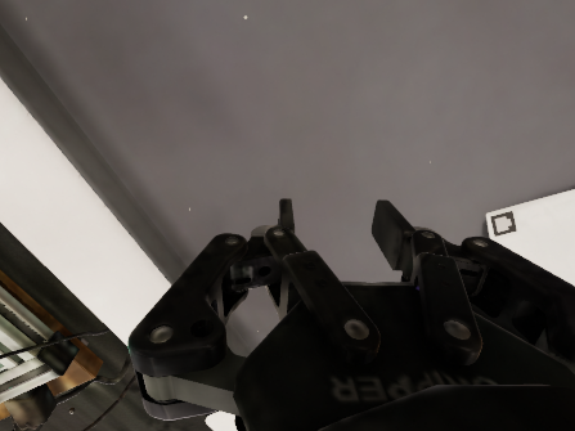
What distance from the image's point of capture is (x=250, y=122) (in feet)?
0.772

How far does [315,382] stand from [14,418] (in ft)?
1.743

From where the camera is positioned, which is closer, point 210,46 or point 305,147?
point 210,46

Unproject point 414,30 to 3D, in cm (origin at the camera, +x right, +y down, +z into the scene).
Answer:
(9.1, -13.3, 21.8)

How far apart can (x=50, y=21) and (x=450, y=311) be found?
27.9 cm

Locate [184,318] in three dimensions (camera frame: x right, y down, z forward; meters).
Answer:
(-0.028, 0.027, 0.080)

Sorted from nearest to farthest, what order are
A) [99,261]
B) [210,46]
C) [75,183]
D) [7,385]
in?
[210,46] < [75,183] < [99,261] < [7,385]

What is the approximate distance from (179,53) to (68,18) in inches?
2.86

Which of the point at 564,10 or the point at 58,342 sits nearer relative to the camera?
the point at 564,10

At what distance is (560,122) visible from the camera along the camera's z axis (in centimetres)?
25.7

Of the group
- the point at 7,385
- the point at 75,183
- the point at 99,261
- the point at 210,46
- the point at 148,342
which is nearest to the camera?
the point at 148,342

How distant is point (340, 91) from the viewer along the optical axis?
231 mm

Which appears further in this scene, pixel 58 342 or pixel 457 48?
pixel 58 342

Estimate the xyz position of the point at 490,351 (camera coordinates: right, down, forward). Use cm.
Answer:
(5.1, 3.4, 7.8)

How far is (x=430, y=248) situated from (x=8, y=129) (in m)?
0.299

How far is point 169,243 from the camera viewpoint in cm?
27.4

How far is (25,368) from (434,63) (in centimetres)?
51.5

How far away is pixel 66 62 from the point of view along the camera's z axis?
207 mm

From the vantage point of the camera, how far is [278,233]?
0.398 feet

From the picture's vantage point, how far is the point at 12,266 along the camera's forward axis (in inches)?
41.42

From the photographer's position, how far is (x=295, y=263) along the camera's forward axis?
0.320ft

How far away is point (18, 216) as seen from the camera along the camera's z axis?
255mm

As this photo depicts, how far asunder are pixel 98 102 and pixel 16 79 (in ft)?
0.154
